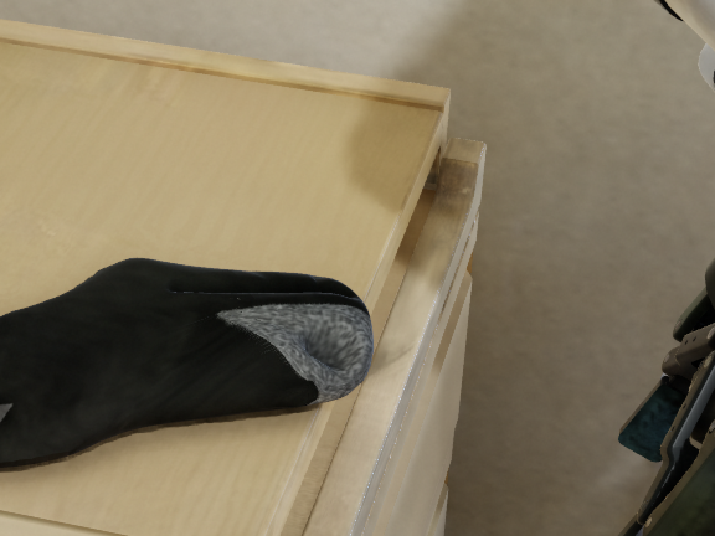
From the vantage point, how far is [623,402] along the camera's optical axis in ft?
4.113

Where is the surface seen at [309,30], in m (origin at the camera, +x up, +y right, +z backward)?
(0.133, -0.027, -1.170)

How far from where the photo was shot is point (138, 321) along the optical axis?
2.745 ft

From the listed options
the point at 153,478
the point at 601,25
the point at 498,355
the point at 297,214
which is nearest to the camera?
the point at 153,478

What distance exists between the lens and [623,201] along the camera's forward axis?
1183 millimetres

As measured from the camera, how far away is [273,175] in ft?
3.229

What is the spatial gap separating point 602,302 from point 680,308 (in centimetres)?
4.5

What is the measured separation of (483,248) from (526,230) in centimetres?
2.9

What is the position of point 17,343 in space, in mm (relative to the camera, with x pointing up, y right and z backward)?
(-30, -135, -833)

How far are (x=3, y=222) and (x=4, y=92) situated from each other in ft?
0.398

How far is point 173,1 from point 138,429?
0.421 m

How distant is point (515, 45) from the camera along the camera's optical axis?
3.764 ft

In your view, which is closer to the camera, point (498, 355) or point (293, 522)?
point (293, 522)

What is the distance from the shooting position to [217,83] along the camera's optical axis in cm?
105.7

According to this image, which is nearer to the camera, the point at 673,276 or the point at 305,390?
the point at 305,390

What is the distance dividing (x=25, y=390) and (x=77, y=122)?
0.240 m

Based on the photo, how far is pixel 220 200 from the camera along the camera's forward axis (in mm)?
963

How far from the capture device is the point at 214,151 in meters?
1.000

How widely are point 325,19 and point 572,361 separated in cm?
25.6

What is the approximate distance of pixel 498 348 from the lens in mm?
1253

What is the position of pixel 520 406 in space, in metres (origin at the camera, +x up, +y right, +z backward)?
(-0.084, 0.099, -1.272)

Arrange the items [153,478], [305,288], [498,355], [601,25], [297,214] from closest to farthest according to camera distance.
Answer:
[153,478]
[305,288]
[297,214]
[601,25]
[498,355]
